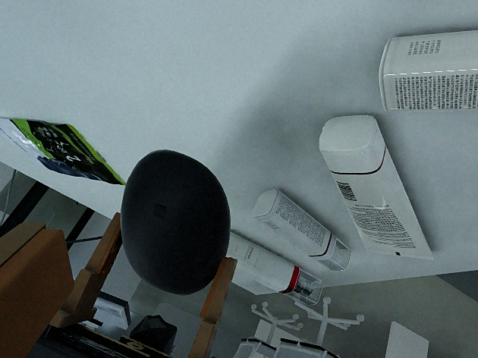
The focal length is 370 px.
Quick check: the black computer mouse wider than 0.1m? Answer in JSON.
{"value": false}
will need to grip the white bottle located at column 283, row 211, how wide is it
(Unit: m) Answer in JSON.
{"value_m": 0.034}
length the white bottle located at column 283, row 211 please
(Unit: m) Answer in JSON.
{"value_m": 0.095}
What is the depth value of the face mask packet (m)? Answer in JSON.
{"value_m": 0.460}
